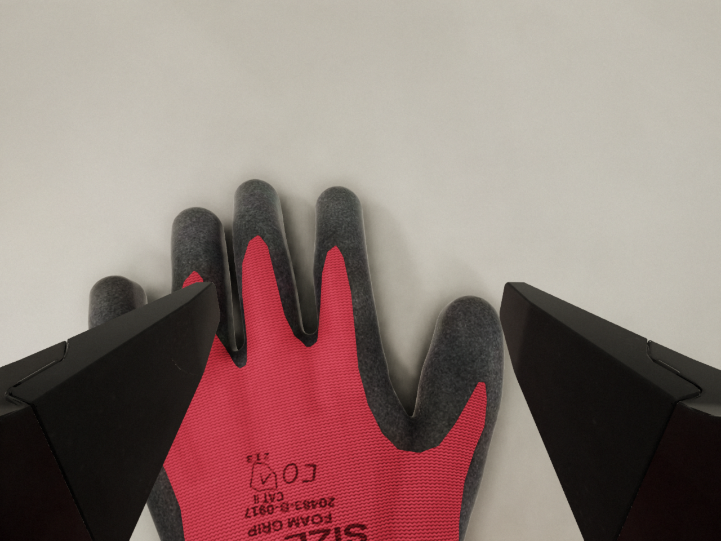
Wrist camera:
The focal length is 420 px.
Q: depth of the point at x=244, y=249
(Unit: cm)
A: 16.1 cm.
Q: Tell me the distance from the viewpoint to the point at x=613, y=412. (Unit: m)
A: 0.062 m.
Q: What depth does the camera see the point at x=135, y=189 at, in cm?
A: 20.6 cm.
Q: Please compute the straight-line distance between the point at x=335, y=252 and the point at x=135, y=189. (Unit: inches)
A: 4.5 in.
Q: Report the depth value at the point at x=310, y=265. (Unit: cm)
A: 19.7 cm.
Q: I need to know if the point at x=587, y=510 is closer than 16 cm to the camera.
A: Yes.
